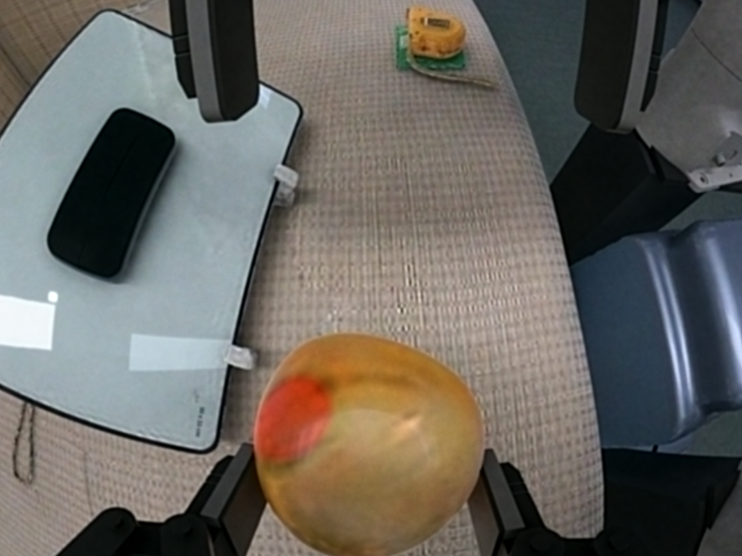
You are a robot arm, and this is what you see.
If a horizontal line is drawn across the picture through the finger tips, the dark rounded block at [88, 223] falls above it.
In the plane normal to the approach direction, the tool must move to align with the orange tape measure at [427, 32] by 5 cm to the right and 28 cm up.
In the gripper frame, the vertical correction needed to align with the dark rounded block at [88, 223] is 8 cm up.
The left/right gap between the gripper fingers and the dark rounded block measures 17 cm to the left.
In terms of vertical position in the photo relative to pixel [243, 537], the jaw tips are further up.
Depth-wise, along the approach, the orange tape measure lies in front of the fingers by 28 cm.
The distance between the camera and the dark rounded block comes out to 15 cm.
